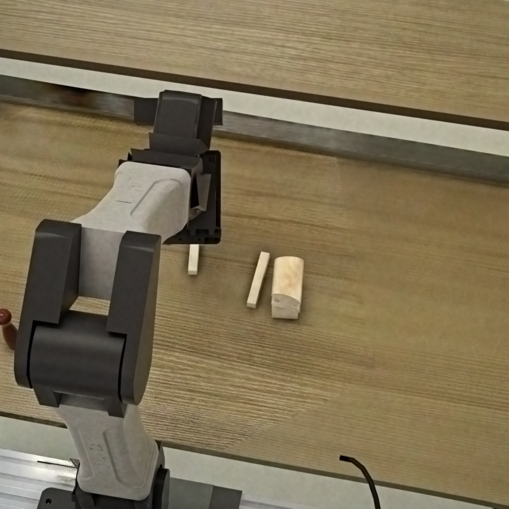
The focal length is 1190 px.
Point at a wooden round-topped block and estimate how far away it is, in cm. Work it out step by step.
Location: (288, 286)
Opposite edges: (285, 308), (289, 256)
Size in the image = √((289 − 285)² + (308 − 256)²) = 52 px
Physical size ≈ 5.7 cm
Depth = focal length × physical size ÷ size in the image = 1190 × 5.7 ÷ 52 = 130.4 cm
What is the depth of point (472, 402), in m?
1.29
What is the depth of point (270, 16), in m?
1.40
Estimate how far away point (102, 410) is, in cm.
90.4
